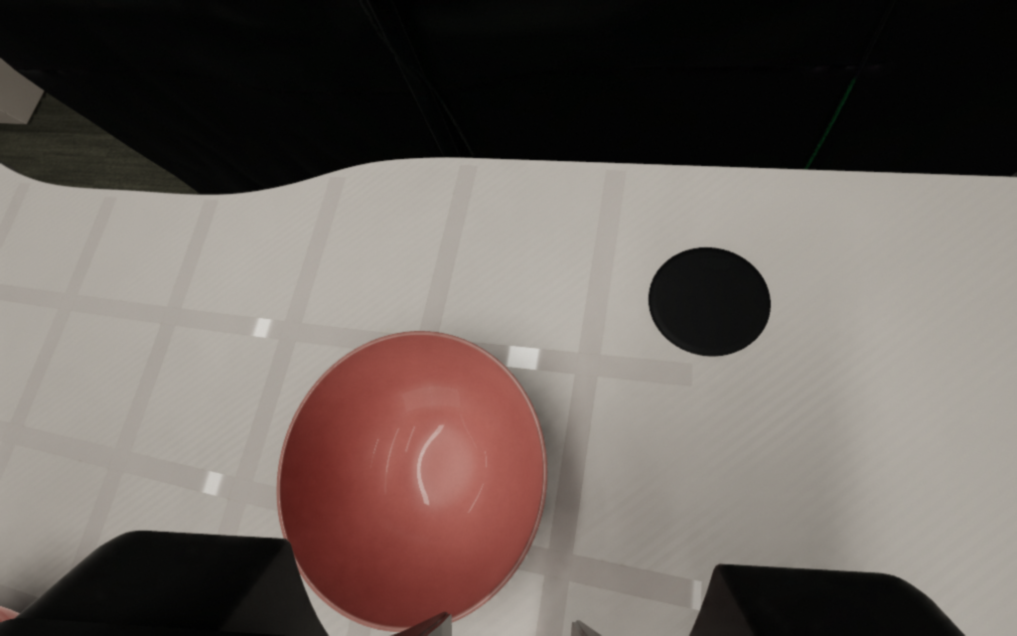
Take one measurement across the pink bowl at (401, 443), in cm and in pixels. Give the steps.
Physical size ≈ 11.7 cm
Opposite edges: (277, 503), (547, 456)
Apparent size = sqrt((547 - 277)^2 + (503 - 456)^2) = 274 px
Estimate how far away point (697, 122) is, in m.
0.609
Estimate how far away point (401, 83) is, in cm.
64.9
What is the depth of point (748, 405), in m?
0.229
